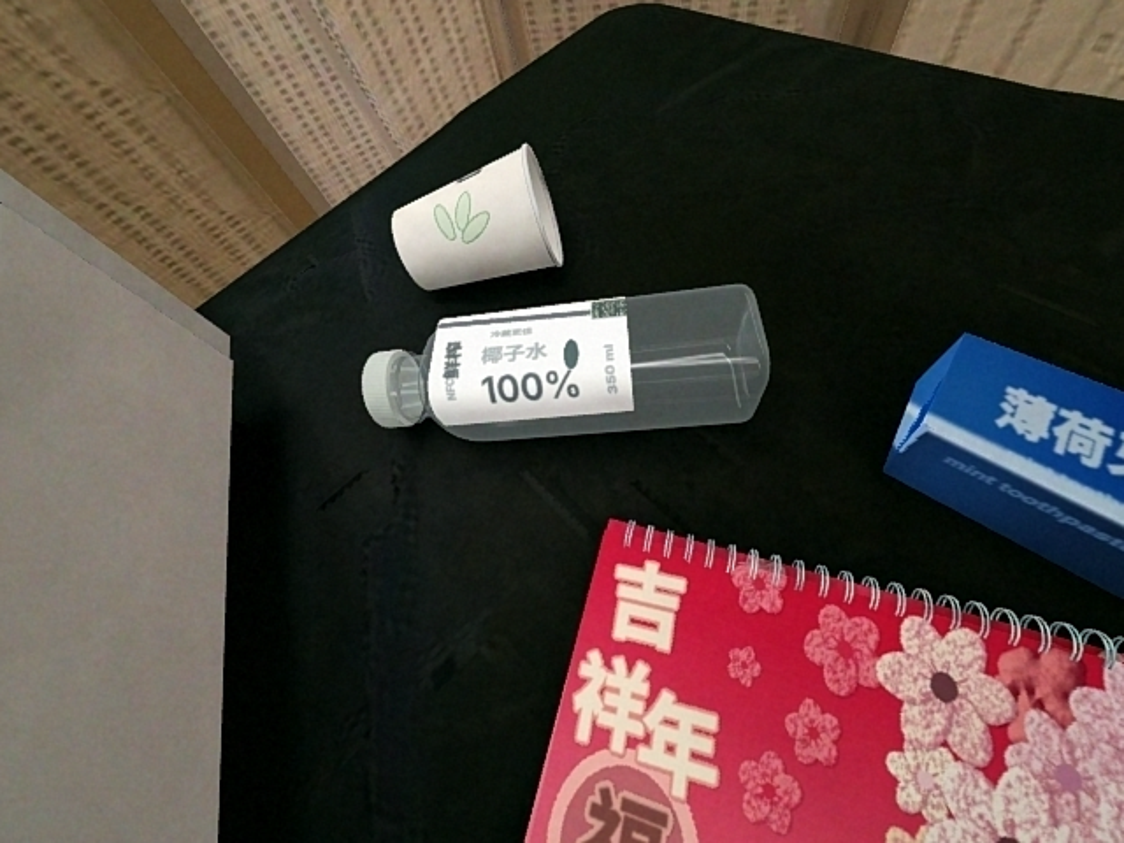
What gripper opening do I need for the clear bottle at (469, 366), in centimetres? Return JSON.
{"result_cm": 6.0}

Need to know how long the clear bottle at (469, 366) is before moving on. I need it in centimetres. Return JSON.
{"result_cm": 16.8}

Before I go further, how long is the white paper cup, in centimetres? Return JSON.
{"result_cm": 10.3}

